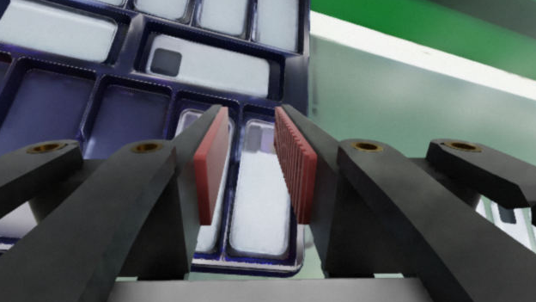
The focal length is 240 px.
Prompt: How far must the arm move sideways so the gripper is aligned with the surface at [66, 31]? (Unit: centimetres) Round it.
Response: Approximately 18 centimetres left.

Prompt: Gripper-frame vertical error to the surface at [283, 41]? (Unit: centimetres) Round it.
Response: Shift 6 centimetres up.

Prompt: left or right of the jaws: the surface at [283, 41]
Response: Right, that's it.

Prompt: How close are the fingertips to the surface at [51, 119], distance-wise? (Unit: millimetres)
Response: Looks like 198 millimetres.

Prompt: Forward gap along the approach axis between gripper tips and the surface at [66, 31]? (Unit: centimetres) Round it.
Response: About 15 centimetres, forward only.

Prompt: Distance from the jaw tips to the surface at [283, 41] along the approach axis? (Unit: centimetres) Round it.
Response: About 21 centimetres along the axis.

